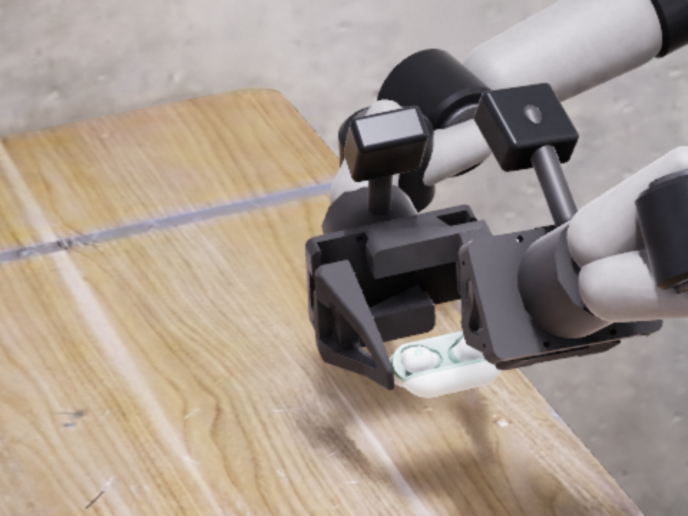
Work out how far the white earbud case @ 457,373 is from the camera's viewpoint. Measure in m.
1.90
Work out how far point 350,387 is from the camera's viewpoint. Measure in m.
2.09
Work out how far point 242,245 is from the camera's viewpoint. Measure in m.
2.31
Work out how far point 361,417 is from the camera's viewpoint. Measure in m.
2.05
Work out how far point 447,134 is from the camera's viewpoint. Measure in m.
2.08
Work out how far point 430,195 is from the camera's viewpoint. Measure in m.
2.08
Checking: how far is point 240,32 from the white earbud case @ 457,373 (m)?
0.72
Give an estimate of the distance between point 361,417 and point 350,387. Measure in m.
0.04
